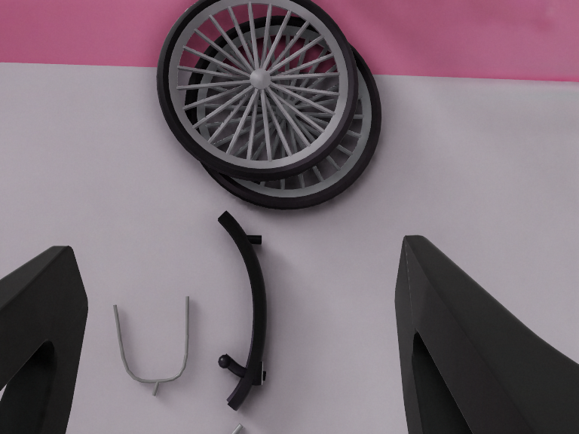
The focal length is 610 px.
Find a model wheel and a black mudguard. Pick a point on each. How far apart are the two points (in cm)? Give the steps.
Model wheel: at (338, 128), depth ≈ 21.0 cm
Black mudguard: at (247, 381), depth ≈ 19.9 cm
Difference across the image ≈ 9.0 cm
Depth difference = 21.0 - 19.9 = 1.1 cm
Distance = sqrt(difference across the image^2 + depth difference^2) = sqrt(9.0^2 + 1.1^2) = 9.1 cm
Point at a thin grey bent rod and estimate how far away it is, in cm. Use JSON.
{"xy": [117, 326], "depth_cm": 20.0}
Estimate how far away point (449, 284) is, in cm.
7.4
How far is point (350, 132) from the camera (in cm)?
21.6
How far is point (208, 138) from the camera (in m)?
0.209
